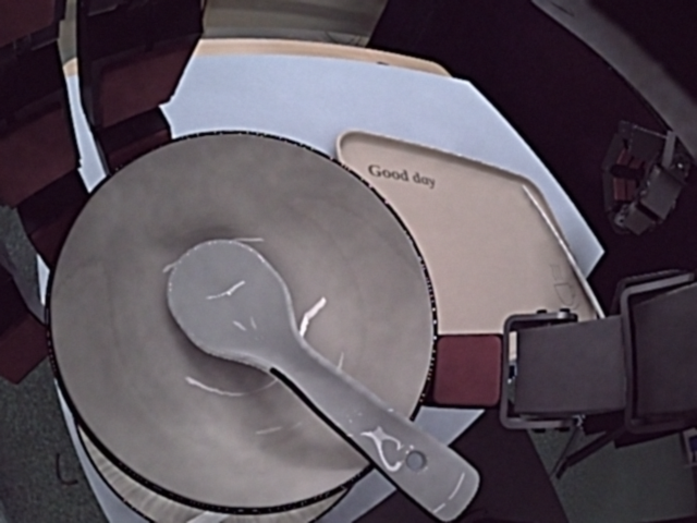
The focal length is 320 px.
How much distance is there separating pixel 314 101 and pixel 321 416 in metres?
0.360

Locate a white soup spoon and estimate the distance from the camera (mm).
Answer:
(210, 289), 123 mm

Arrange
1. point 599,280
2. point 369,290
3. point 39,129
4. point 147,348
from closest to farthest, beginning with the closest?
point 39,129, point 147,348, point 369,290, point 599,280

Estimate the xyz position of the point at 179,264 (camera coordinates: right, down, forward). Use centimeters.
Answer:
(-6.8, 0.1, 11.7)

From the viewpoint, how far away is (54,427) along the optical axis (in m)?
0.477

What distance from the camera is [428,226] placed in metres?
0.315

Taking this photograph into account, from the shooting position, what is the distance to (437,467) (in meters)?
0.068

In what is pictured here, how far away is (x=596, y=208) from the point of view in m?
1.219

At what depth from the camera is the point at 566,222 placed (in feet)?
1.622

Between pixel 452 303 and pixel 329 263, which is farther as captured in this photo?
pixel 452 303

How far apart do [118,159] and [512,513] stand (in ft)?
2.435

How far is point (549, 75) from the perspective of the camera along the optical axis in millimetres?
1090

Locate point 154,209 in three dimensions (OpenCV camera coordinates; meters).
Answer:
(-0.072, -0.019, 0.103)

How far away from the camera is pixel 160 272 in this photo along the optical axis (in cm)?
11.5

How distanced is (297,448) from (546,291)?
372 millimetres

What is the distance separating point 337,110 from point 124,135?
0.317m

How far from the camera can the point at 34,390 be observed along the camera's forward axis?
487 millimetres

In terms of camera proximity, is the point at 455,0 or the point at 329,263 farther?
the point at 455,0
